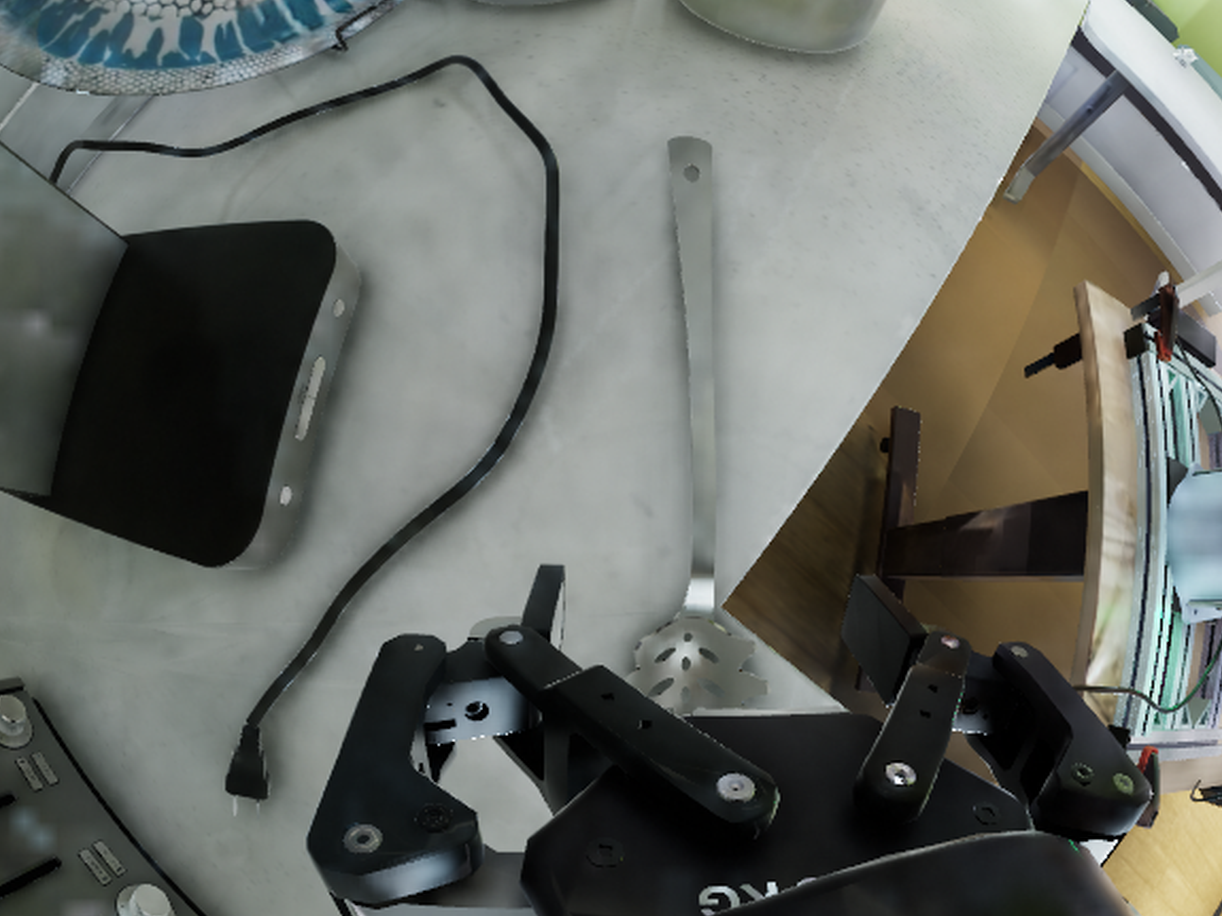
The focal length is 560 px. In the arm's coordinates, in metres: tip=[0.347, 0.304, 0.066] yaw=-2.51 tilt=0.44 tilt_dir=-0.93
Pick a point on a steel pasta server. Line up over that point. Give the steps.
Steel pasta server: pixel (698, 598)
Spot straight below the gripper: (673, 579)
Error right in the picture ≈ 0.007 m
Error up in the picture ≈ -0.007 m
Picture right, in the arm's axes = (cos(yaw), sin(yaw)) = (cos(-2.51), sin(-2.51)) = (-0.807, -0.590)
Picture up, in the arm's axes = (-sin(yaw), cos(yaw)) = (0.590, -0.807)
Move = error right × picture right + error up × picture up = 0.007 × (-0.807, -0.590) + (-0.007) × (0.590, -0.807) = (-0.010, 0.002) m
Target = tip + move = (0.347, 0.304) + (-0.010, 0.002) = (0.337, 0.306) m
Length of the move = √((-0.010)² + 0.002²) = 0.010 m
Lined up to begin with (within 0.02 m)? 0.010 < 0.02, so yes
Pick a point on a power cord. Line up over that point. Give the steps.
Power cord: pixel (249, 764)
Spot straight below the gripper: (673, 579)
Error right in the picture ≈ -0.197 m
Error up in the picture ≈ -0.102 m
Picture right, in the arm's axes = (cos(yaw), sin(yaw)) = (cos(-2.51), sin(-2.51)) = (-0.807, -0.590)
Picture up, in the arm's axes = (-sin(yaw), cos(yaw)) = (0.590, -0.807)
Move = error right × picture right + error up × picture up = -0.197 × (-0.807, -0.590) + (-0.102) × (0.590, -0.807) = (0.099, 0.199) m
Target = tip + move = (0.347, 0.304) + (0.099, 0.199) = (0.446, 0.503) m
Length of the move = √(0.099² + 0.199²) = 0.222 m
Lined up to begin with (within 0.02 m)? 0.222 ≥ 0.02, so no
